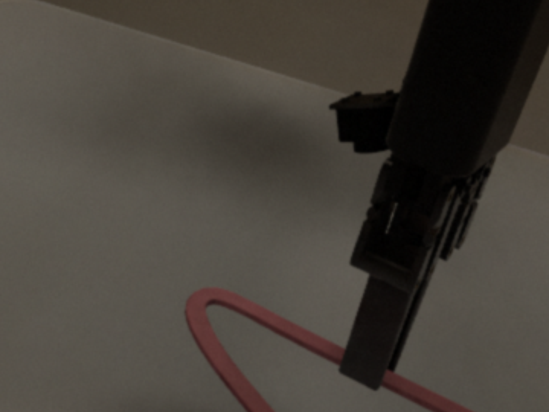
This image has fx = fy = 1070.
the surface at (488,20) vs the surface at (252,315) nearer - The surface at (488,20).
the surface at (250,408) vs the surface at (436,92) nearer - The surface at (436,92).
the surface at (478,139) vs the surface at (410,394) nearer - The surface at (478,139).
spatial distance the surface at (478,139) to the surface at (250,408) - 16.7 centimetres.
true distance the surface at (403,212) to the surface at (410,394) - 8.9 centimetres.
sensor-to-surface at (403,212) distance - 51.7 centimetres.
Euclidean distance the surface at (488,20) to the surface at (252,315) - 20.9 centimetres.
